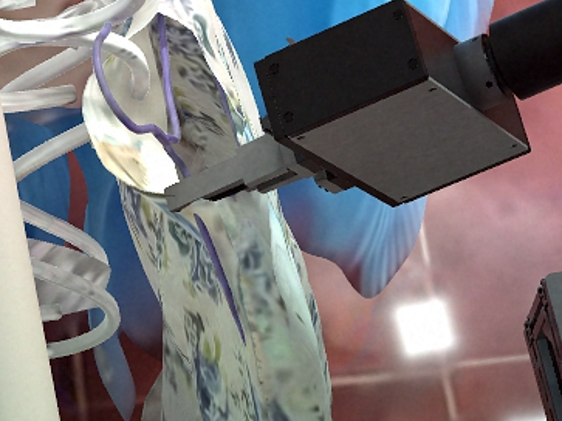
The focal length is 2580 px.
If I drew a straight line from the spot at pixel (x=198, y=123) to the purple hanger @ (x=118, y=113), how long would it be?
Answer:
I get 0.49 metres.
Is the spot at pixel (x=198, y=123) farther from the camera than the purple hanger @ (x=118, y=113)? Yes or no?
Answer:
Yes.
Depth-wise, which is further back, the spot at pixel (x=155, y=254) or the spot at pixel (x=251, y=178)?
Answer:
I think the spot at pixel (x=155, y=254).
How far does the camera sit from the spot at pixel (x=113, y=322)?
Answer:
I'd estimate 1.74 metres.
